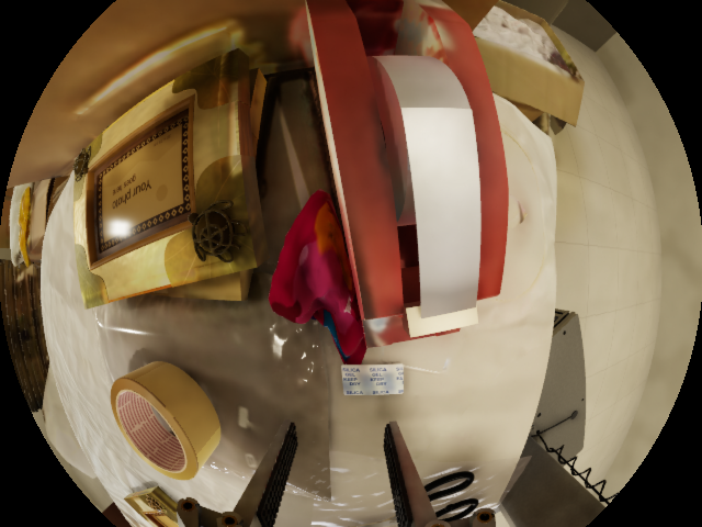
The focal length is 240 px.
Determine the distance from the spot at pixel (407, 376) to the packing tape roll at (153, 438). Use inches.

9.5 inches

How far do you reckon the silica gel packet at (361, 381) is from the black handled scissors at (440, 482)? Use inches.

5.7 inches

Tell me how far into the scene the crumpled magenta cloth at (310, 276) sits, measured from the camera. Use inches.

5.5 inches

